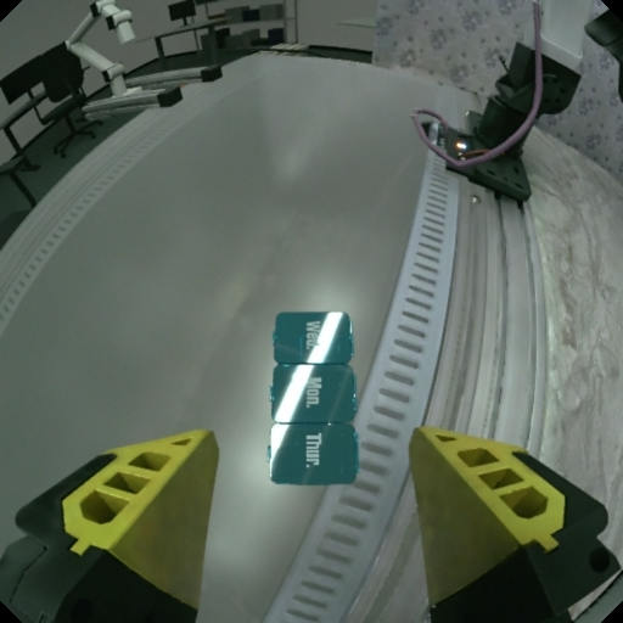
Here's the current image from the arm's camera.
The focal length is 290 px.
Compare the depth of point (504, 285) and the teal pill organizer seen at (312, 416). Which is farther?
=> point (504, 285)
What is the distance between the camera and point (492, 196)?
=> 24.8 cm
Of point (487, 488) and point (621, 366), which has the smaller depth?
=> point (487, 488)
At what distance from the camera does point (455, 467) appear?
=> 6.1 cm
distance from camera to point (573, 310)?
=> 18.3 cm
How far apart are point (455, 467) and point (616, 409) in real space, point to point?
=> 23.6 cm
How far away does point (616, 409) sit from the point where this was shot?
=> 13.9 cm
